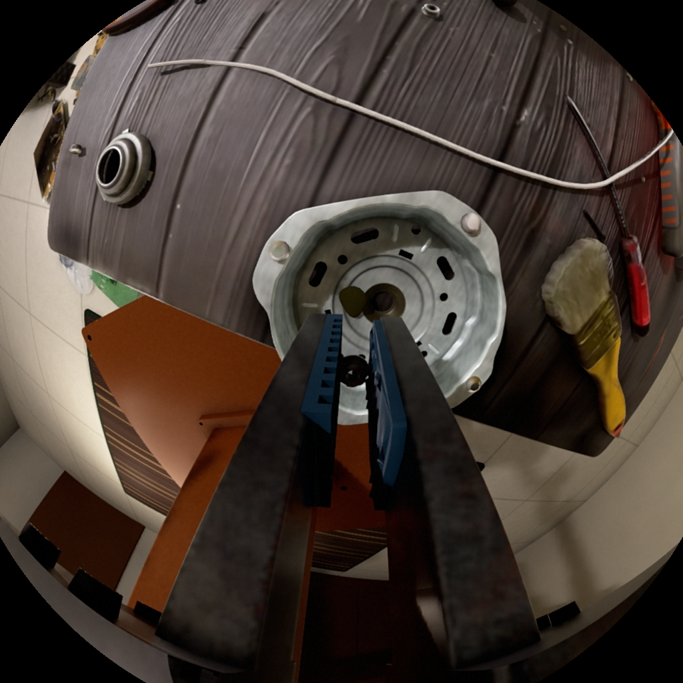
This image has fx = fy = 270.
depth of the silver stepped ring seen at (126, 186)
9.1 centimeters
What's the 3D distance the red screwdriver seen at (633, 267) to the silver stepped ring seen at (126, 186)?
28.9 centimeters
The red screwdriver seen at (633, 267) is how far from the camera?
9.1 centimeters
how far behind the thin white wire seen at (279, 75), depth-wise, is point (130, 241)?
3.6 centimeters
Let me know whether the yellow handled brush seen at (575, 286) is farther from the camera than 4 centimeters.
yes
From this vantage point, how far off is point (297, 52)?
7.1 centimeters
